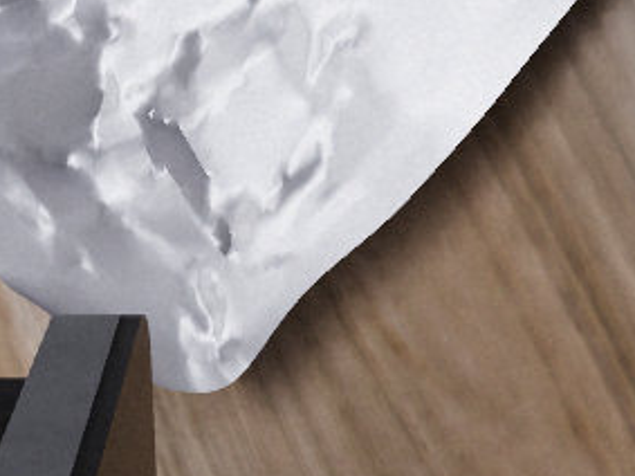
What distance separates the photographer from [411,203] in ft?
1.014

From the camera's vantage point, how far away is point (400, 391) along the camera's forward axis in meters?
0.314

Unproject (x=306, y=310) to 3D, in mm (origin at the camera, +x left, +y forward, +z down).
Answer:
(2, 324, 14)

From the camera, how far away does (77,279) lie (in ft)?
1.045

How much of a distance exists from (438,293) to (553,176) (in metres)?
0.032

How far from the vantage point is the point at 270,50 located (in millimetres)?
311

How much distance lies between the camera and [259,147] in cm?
31.0

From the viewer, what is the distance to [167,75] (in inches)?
12.47

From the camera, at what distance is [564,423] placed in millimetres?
296

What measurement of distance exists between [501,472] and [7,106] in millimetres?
116

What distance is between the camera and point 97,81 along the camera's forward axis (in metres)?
0.323

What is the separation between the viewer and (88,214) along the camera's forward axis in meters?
0.318

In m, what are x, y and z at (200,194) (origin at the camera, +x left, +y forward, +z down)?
(0.022, 0.314, -0.008)

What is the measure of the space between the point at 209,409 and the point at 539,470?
0.242 ft

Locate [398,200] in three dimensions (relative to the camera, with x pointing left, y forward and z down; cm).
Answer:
(-1.4, 29.5, -0.6)
